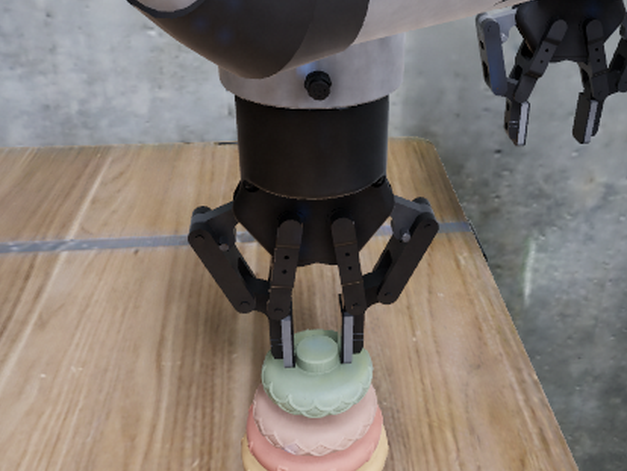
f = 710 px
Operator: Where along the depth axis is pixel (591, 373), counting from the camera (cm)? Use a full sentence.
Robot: Along the camera's viewing axis, pixel (591, 373) is 114.0 cm out.
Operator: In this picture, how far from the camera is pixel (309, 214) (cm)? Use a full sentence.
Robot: The z-distance from the camera to pixel (309, 214) is 36.9 cm.
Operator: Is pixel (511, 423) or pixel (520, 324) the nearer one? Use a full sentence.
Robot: From the camera's viewpoint, the closer of pixel (511, 423) and pixel (520, 324) is pixel (511, 423).
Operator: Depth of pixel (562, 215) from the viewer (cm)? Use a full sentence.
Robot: Along the camera's viewing axis, pixel (562, 215) is 98.3 cm out.
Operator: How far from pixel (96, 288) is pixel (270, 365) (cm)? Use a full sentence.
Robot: A straight line from pixel (270, 365) to pixel (96, 288) would be 26.7 cm long.
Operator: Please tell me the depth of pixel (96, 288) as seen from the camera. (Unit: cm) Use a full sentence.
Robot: In this image, the depth of pixel (96, 288) is roughly 64.0 cm.
